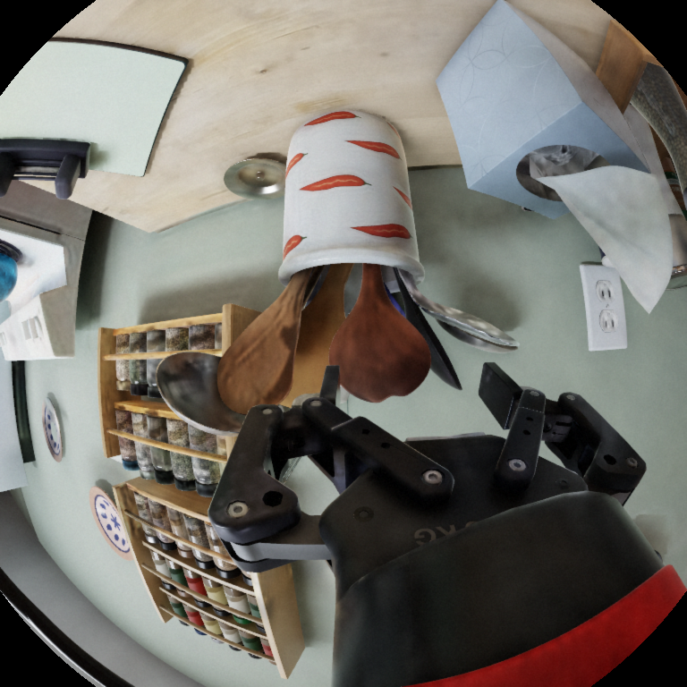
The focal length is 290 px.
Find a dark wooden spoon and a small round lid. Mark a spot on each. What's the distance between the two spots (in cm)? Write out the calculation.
Dark wooden spoon: at (377, 362), depth: about 18.0 cm
Small round lid: at (259, 175), depth: about 32.9 cm
Offset across the image: about 26.7 cm
Depth offset = 32.9 - 18.0 = 14.9 cm
Straight-line distance = sqrt(offset across the image^2 + depth offset^2) = sqrt(26.7^2 + 14.9^2) = 30.6 cm
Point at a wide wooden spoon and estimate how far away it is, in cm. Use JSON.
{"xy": [267, 375], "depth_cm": 21.6}
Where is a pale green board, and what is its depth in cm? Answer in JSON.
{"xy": [140, 85], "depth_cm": 14.1}
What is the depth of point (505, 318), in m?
0.31
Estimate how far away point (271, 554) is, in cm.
6.3
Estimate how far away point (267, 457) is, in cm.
8.6
